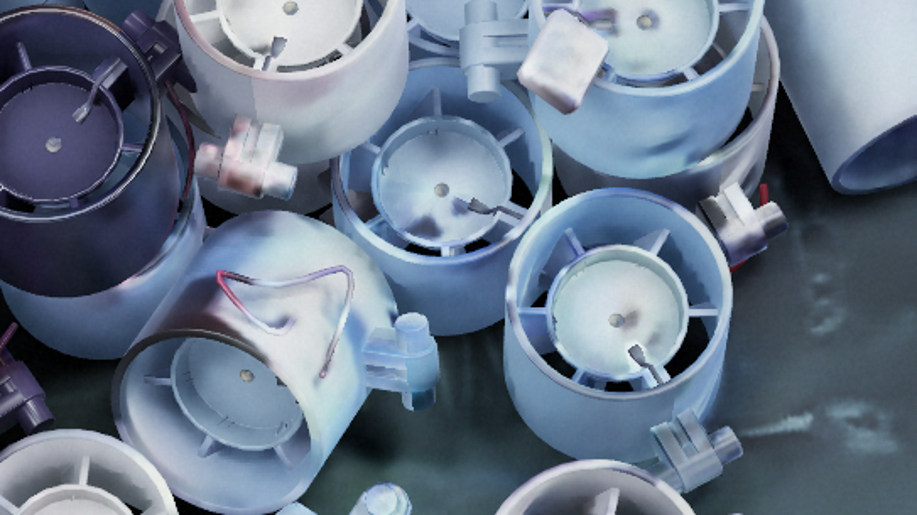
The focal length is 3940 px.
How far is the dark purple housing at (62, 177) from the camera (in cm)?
101.2
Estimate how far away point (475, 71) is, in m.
0.970
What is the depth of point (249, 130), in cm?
96.5
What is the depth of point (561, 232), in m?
0.994
